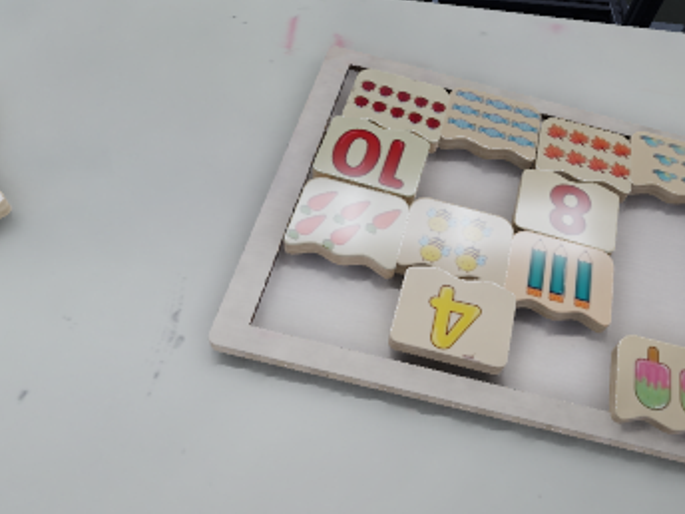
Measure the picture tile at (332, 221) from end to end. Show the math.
Physical size: about 3.5 cm
Edges: (294, 212), (401, 239)
Size in the image = sqrt((401 - 294)^2 + (239 - 212)^2) = 110 px
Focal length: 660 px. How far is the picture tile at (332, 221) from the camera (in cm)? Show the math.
Distance = focal length * physical size / size in the image = 660 * 3.5 / 110 = 21.0 cm
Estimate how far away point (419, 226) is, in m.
0.21
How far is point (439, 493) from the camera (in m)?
0.18
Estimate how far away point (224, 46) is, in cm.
25.3
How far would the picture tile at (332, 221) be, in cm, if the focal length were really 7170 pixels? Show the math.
Distance = focal length * physical size / size in the image = 7170 * 3.5 / 110 = 228.1 cm
